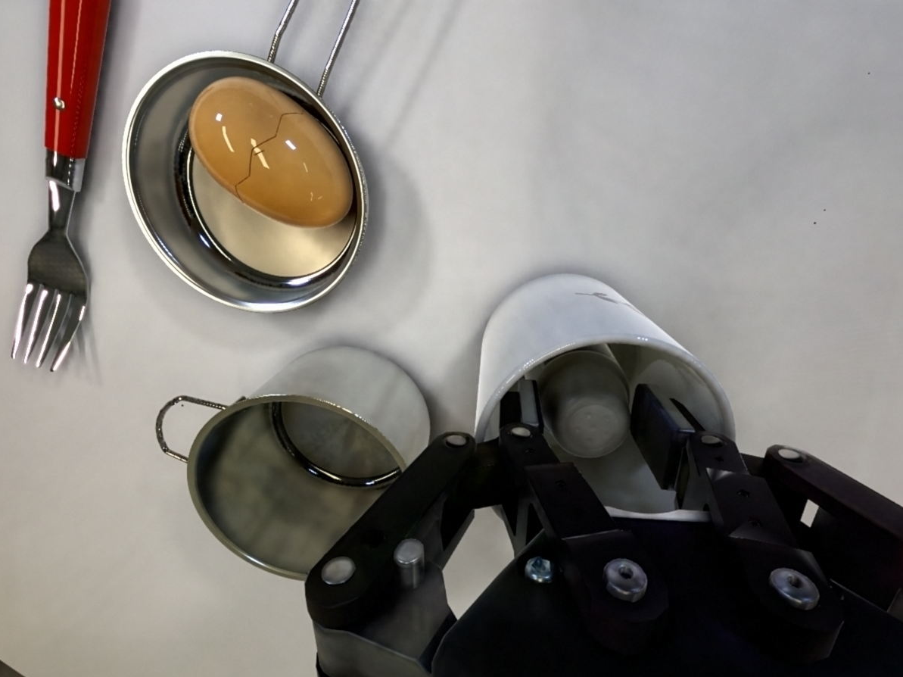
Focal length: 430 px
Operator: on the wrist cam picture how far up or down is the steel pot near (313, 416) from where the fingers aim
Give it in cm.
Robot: 4.2 down
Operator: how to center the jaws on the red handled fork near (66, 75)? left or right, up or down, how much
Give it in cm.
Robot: 20.9 left and 12.0 up
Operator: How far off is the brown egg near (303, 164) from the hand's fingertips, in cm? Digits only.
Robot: 13.7
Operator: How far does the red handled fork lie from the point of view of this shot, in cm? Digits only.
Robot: 17.6
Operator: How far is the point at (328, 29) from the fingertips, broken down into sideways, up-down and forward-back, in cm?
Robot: 10.4 left, 13.8 up and 6.1 forward
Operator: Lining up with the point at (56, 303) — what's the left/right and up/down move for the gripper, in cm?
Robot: 26.2 left and 2.2 up
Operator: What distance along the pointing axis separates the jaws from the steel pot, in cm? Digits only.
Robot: 5.9
